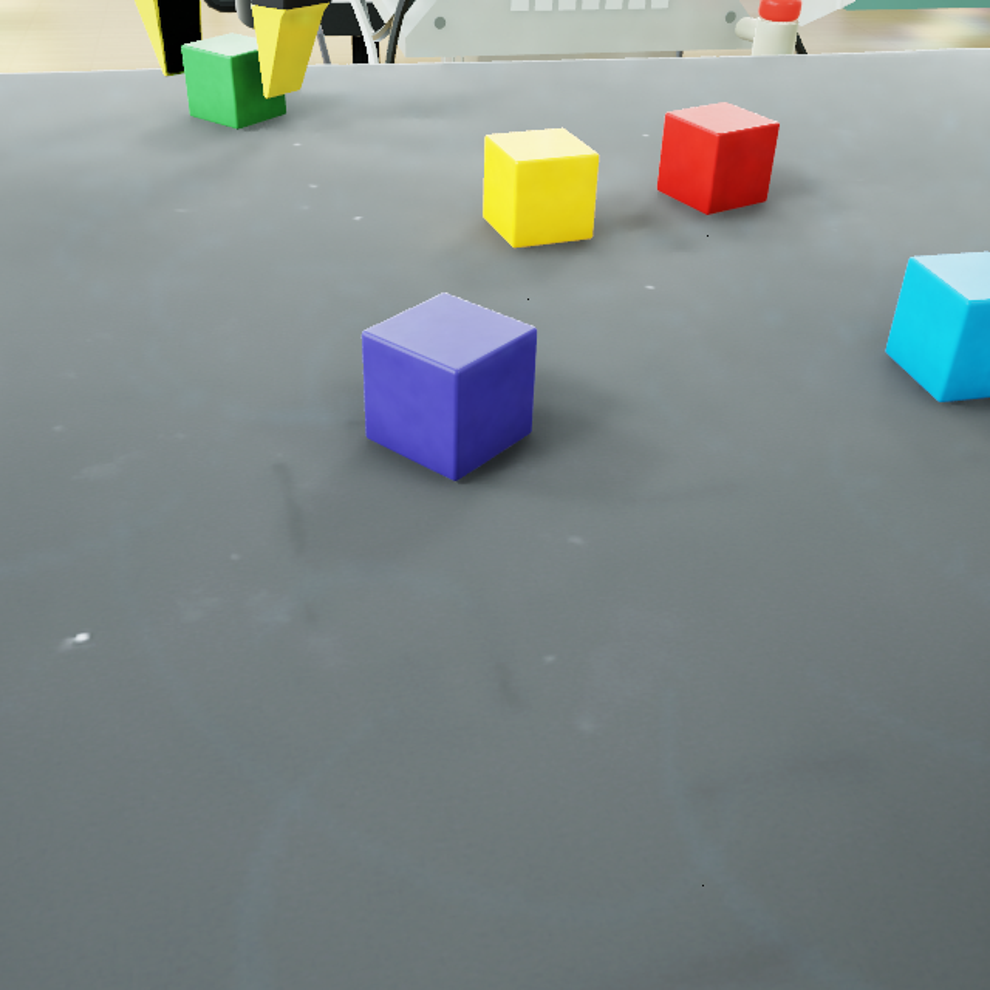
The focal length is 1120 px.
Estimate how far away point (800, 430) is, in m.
0.288
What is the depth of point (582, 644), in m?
0.220
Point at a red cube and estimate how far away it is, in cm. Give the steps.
Position in the image: (699, 150)
Edge pixels: (660, 148), (771, 168)
Apparent span = sqrt((771 - 660)**2 + (168 - 148)**2) = 113 px
Real span ~ 4.1 cm
Distance = focal length * real span / apparent span = 1120 * 4.1 / 113 = 40.6 cm
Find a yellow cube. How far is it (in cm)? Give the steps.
Position in the image: (534, 204)
Edge pixels: (540, 129), (540, 244)
Apparent span = 244 - 129 = 115 px
Real span ~ 4.1 cm
Distance = focal length * real span / apparent span = 1120 * 4.1 / 115 = 39.9 cm
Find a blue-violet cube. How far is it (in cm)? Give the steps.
Position in the image: (426, 376)
Edge pixels: (363, 386), (533, 386)
Apparent span = 533 - 363 = 170 px
Real span ~ 4.1 cm
Distance = focal length * real span / apparent span = 1120 * 4.1 / 170 = 27.0 cm
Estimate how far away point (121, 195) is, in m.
0.409
